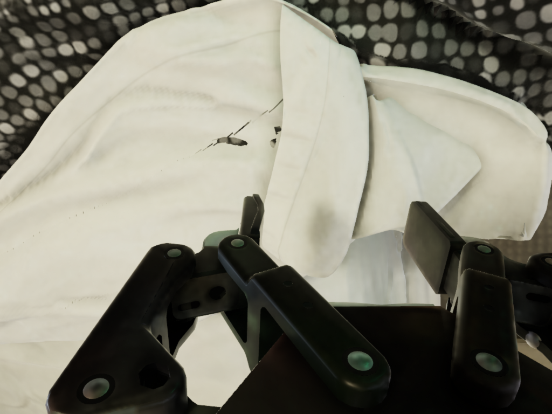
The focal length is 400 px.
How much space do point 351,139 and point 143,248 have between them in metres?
0.15

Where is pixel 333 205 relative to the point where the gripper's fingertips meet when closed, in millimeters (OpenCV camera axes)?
(7, -4, 44)

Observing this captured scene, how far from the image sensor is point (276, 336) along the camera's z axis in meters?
0.11

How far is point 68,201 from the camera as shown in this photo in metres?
0.27

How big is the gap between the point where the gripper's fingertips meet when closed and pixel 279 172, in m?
0.06

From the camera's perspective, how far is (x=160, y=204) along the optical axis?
0.828 ft

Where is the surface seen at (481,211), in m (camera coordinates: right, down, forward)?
(0.128, 0.003, 0.247)

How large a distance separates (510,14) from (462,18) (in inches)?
1.44

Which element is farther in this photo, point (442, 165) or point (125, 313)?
point (442, 165)

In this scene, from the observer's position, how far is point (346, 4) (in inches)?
8.38

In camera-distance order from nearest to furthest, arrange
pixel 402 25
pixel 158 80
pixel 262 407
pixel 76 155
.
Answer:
pixel 262 407, pixel 402 25, pixel 158 80, pixel 76 155

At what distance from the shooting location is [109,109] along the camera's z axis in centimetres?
24.2

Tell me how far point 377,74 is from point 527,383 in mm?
168

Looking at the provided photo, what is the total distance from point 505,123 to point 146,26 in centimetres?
20.6

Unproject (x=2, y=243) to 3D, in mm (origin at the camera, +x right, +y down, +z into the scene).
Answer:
(-209, 28, 303)

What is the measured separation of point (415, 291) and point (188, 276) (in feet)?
1.21

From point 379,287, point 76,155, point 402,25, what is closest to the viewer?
point 402,25

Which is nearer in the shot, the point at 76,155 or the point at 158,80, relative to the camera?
the point at 158,80

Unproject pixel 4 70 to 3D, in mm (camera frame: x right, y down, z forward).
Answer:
(-159, -80, 232)

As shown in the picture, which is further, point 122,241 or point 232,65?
point 122,241

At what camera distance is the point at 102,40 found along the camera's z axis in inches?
9.08

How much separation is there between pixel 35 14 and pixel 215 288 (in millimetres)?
195

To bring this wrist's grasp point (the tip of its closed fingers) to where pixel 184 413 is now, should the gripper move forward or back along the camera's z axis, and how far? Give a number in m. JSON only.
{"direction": "back", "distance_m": 0.097}

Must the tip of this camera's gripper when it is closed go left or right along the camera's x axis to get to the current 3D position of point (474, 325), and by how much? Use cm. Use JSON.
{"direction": "right", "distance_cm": 1.9}

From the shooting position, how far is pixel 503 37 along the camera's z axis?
0.21 meters

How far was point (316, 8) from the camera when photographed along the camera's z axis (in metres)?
0.22

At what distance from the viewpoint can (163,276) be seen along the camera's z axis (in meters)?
0.10
